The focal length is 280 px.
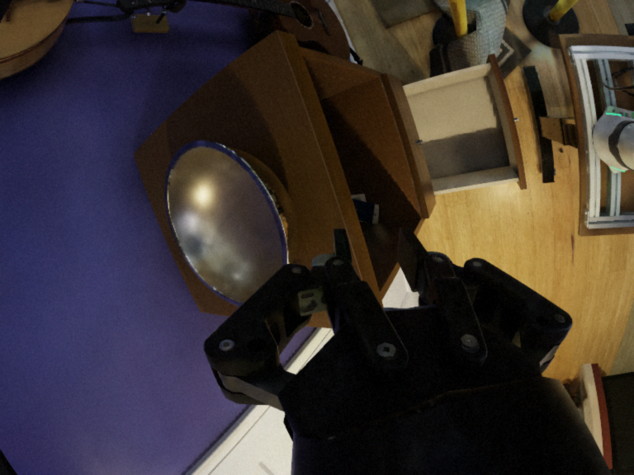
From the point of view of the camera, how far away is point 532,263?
4.781ft

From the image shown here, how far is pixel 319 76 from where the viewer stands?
1.391 ft

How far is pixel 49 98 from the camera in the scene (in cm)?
32.5

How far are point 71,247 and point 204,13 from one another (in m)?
0.757

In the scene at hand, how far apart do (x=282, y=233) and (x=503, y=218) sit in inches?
66.49

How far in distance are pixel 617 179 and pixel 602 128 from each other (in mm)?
169

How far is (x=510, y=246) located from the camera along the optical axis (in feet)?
4.934

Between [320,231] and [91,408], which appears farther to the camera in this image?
[91,408]

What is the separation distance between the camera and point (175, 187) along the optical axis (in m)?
0.324

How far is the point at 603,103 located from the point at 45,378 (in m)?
1.404

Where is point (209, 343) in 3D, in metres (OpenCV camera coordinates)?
(-0.033, 0.033, 0.080)

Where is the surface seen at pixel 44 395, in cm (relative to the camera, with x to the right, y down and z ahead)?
(-47.1, 27.4, 27.5)

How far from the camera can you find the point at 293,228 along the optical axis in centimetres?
27.3

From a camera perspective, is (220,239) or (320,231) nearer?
(320,231)

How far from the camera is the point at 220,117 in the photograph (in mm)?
325

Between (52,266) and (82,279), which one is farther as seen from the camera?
(82,279)

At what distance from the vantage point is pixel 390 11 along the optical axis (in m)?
1.264
